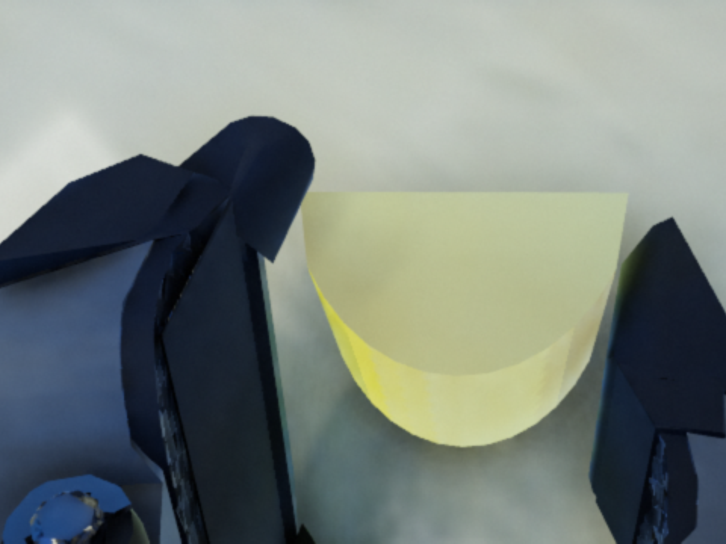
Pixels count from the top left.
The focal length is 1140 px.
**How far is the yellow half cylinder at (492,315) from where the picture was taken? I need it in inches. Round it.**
4 inches.

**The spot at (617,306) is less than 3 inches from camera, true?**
No

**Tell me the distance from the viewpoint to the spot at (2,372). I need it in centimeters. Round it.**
The camera is 9 centimeters from the spot at (2,372).

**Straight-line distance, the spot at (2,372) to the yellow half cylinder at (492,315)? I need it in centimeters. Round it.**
Estimated: 5 centimeters.

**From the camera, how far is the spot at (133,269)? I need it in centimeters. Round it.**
9 centimeters from the camera.

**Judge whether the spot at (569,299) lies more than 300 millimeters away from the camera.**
No

